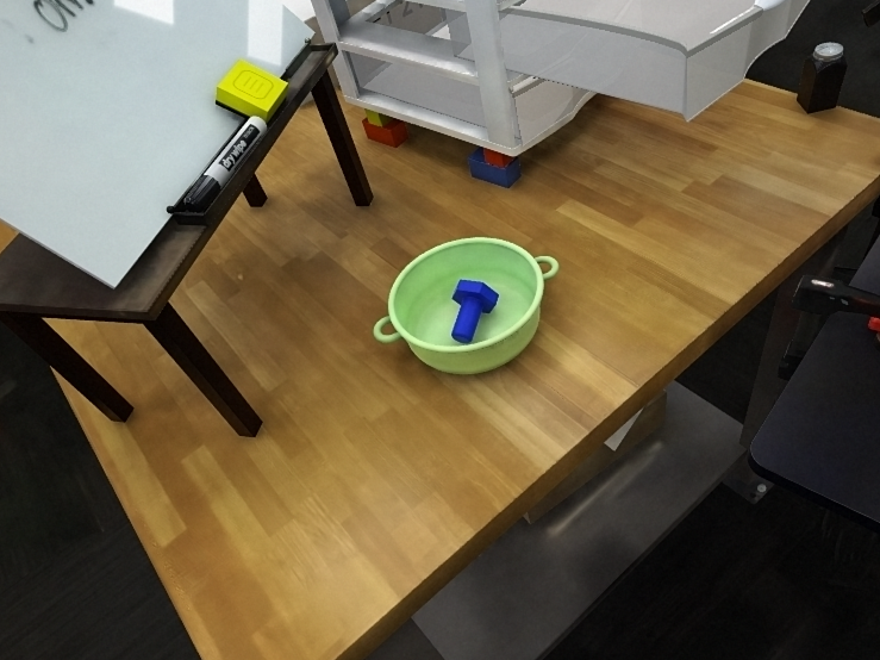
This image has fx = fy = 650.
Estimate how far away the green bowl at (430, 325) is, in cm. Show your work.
True size ≈ 15.5 cm
Opposite edges: (397, 277), (536, 328)
Size in pixels = sqrt((536 - 397)^2 + (328 - 277)^2) = 148 px
Distance = focal length * true size / size in pixels = 650 * 15.5 / 148 = 68.1 cm
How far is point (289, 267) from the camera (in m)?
0.803
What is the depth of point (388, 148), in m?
0.924
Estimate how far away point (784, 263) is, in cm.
65.9
